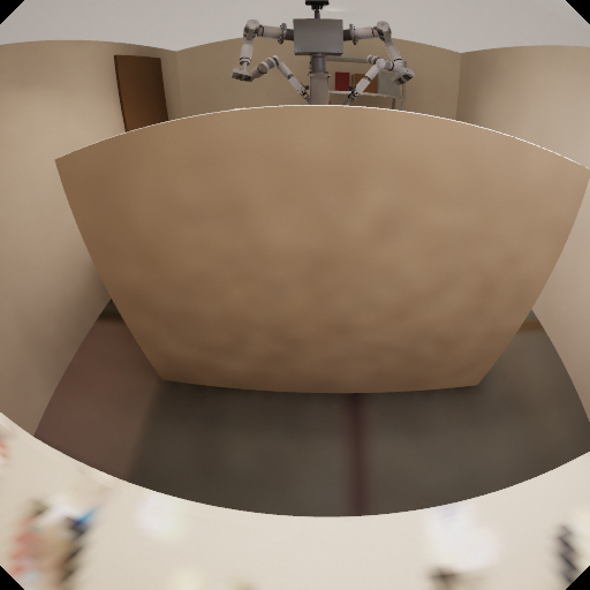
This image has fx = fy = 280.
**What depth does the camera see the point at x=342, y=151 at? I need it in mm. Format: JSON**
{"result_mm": 616}

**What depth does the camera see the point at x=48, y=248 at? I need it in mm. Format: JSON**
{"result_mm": 1292}

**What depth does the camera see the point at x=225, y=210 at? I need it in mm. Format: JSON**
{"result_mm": 743}

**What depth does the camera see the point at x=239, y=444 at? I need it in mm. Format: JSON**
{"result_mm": 1164}

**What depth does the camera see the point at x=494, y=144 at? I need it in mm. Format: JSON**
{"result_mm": 533}

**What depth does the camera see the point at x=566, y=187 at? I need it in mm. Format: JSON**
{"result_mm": 547}

